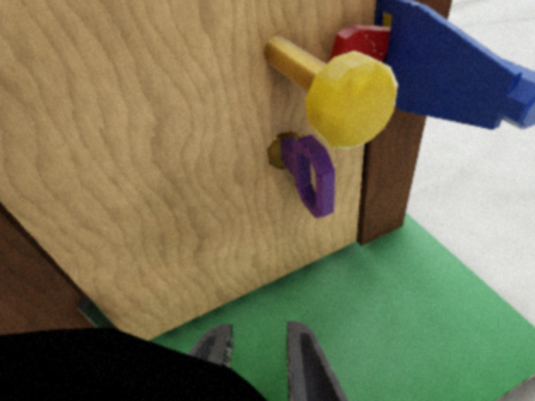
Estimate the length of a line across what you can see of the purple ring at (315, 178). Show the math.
True size ≈ 3.3 cm
Edge pixels: (296, 139), (332, 212)
Size in pixels = √((332 − 296)² + (212 − 139)²) = 81 px
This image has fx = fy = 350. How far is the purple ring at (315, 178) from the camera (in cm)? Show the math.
Depth = focal length × true size ÷ size in pixels = 350 × 3.3 ÷ 81 = 14.3 cm
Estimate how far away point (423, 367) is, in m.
0.182
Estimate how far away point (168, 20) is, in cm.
10.6
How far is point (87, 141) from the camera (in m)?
0.118
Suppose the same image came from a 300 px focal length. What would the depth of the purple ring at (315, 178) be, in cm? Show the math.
Depth = focal length × true size ÷ size in pixels = 300 × 3.3 ÷ 81 = 12.2 cm
